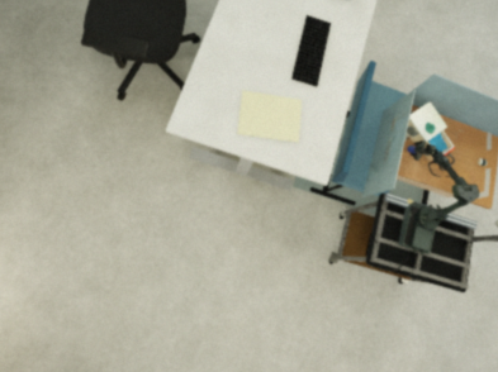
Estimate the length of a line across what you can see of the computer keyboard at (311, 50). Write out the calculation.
True span: about 12.6 cm
Opposite edges: (299, 48), (324, 53)
Span in the image = sqrt((324 - 299)^2 + (53 - 48)^2) = 25 px
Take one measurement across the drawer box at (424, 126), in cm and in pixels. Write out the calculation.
True span: about 15.4 cm
Opposite edges: (414, 111), (432, 137)
Span in the image = sqrt((432 - 414)^2 + (137 - 111)^2) = 32 px
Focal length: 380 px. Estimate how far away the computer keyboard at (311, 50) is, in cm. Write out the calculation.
Depth = focal length * true span / span in the image = 380 * 12.6 / 25 = 191.5 cm
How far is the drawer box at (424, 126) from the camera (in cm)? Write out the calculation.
Depth = focal length * true span / span in the image = 380 * 15.4 / 32 = 182.9 cm
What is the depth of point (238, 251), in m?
2.294
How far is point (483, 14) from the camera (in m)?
3.187
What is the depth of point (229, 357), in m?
2.154
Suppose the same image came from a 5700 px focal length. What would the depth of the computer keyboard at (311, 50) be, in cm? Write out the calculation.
Depth = focal length * true span / span in the image = 5700 * 12.6 / 25 = 2872.8 cm
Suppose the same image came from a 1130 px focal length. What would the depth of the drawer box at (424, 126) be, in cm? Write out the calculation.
Depth = focal length * true span / span in the image = 1130 * 15.4 / 32 = 543.8 cm
